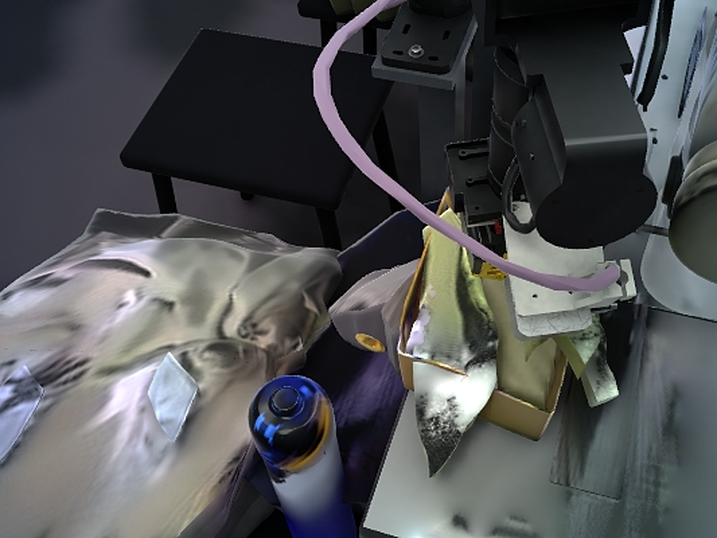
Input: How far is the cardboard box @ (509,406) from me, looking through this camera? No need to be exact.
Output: Depth: 63 cm.
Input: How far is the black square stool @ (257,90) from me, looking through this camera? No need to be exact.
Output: Depth: 137 cm.
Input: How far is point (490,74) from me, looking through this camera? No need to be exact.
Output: Depth: 128 cm.
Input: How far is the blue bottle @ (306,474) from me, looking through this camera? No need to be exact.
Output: Depth: 79 cm.
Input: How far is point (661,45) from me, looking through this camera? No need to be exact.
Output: Depth: 42 cm.
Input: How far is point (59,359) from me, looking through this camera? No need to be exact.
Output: Depth: 92 cm.
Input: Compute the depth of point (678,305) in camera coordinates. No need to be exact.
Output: I'd say 70 cm.
